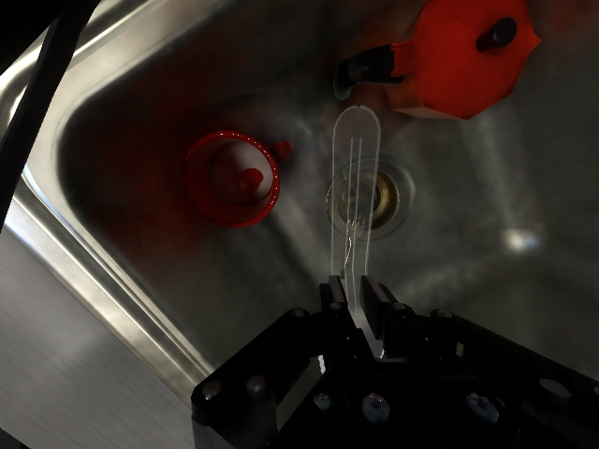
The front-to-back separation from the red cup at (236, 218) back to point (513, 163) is 45 millimetres.
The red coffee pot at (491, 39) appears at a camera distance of 173 millimetres.
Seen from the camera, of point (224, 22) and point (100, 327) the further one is point (100, 327).
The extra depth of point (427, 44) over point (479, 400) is 133 millimetres.
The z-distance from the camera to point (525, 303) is 291 millimetres.
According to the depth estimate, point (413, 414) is 67 millimetres from the camera.
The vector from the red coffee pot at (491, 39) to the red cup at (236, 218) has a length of 251 millimetres.
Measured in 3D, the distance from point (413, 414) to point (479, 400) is 17 millimetres.
